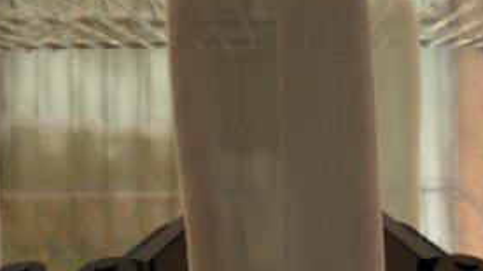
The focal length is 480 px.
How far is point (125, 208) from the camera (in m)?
0.47
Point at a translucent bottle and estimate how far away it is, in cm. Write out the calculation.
Pixel: (315, 221)
Opposite edges: (173, 139), (377, 126)
Span in the image = sqrt((377 - 173)^2 + (139 - 126)^2) = 204 px
True span ≈ 4.8 cm
Distance from the camera = focal length * true span / span in the image = 480 * 4.8 / 204 = 11.3 cm
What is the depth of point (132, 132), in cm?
46.8
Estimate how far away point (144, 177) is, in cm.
46.9
